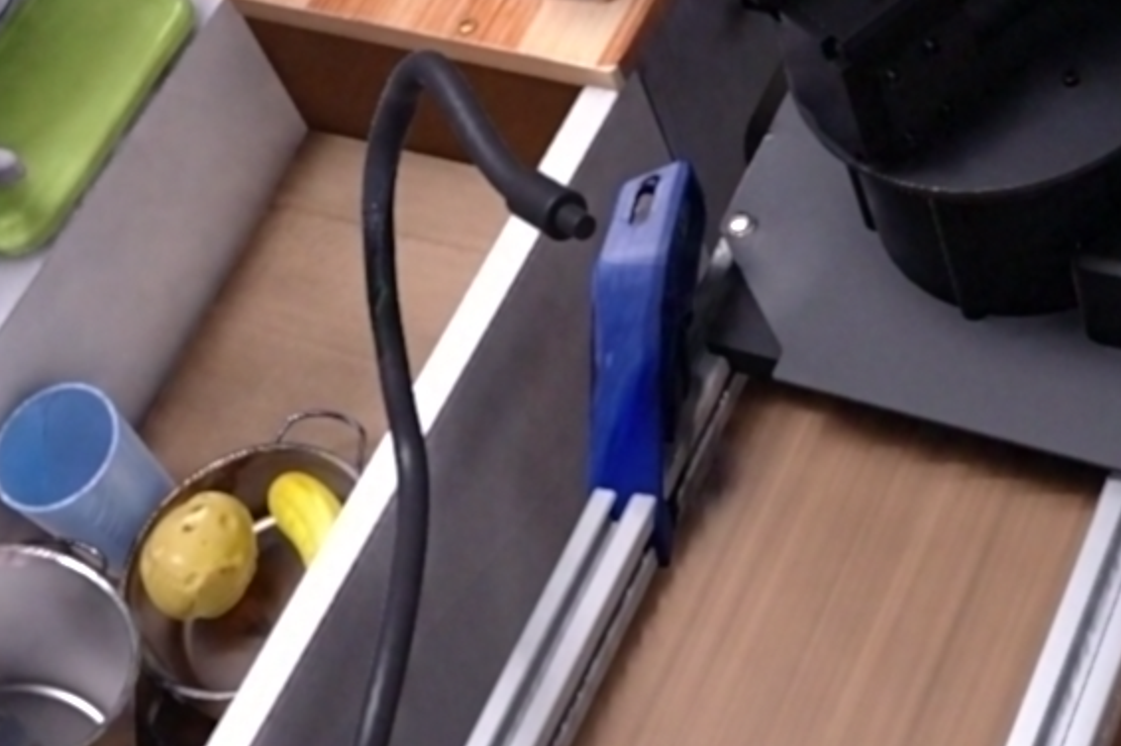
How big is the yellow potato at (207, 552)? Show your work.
Actual size ≈ 4.1 cm
Endpoints: (156, 604), (247, 513)
Size in pixels = sqrt((247 - 156)^2 + (604 - 513)^2) = 129 px
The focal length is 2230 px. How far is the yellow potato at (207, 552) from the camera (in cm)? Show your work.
Depth = focal length * actual size / size in pixels = 2230 * 4.1 / 129 = 70.9 cm
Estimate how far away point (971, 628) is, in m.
0.585
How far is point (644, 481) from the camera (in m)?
0.612
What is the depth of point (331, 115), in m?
0.854
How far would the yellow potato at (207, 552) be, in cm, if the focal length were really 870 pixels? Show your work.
Depth = focal length * actual size / size in pixels = 870 * 4.1 / 129 = 27.7 cm
